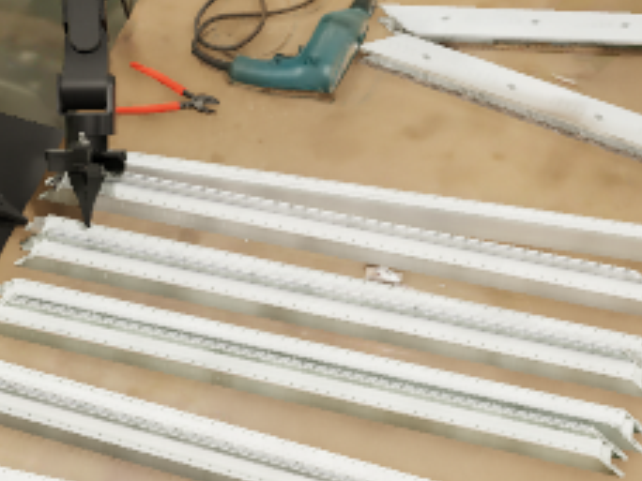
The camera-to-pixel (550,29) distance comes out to 2.74 metres.
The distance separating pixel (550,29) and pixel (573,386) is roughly 0.59 metres.
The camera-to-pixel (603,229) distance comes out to 2.49 metres.
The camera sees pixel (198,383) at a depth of 2.38 metres.
